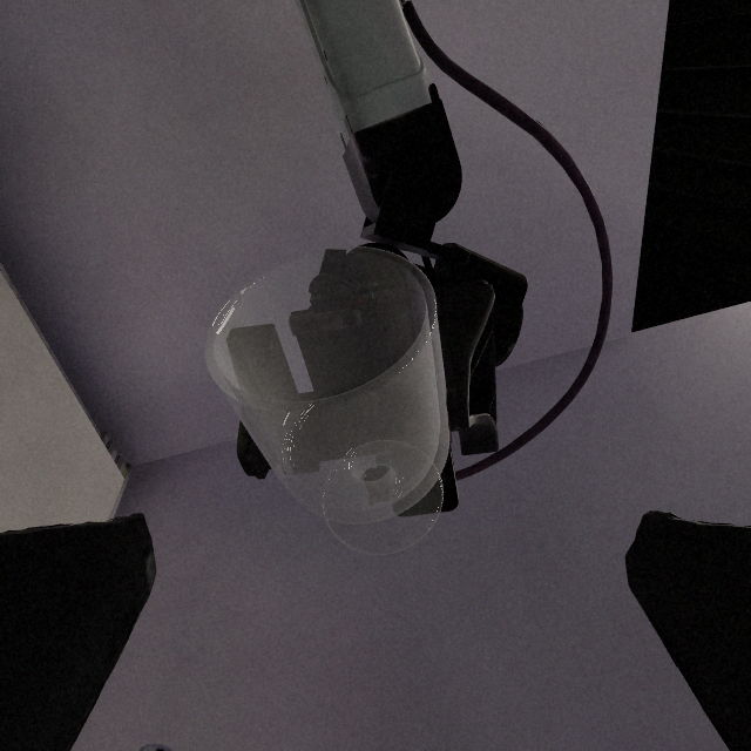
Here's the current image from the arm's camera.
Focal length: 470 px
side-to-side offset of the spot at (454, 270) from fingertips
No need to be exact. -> 2 inches right.
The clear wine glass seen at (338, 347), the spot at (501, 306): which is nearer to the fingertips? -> The clear wine glass seen at (338, 347).
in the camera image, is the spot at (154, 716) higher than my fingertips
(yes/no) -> No.
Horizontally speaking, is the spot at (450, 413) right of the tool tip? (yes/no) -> Yes.
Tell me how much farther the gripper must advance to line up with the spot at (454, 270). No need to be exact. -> 10 inches.
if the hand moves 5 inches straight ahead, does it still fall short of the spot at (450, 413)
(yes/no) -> No.
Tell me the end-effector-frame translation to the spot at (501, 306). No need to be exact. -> 3 inches right, 2 inches down and 10 inches forward.
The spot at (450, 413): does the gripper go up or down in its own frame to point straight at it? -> Down.
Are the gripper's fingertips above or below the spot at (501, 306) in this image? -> Below.
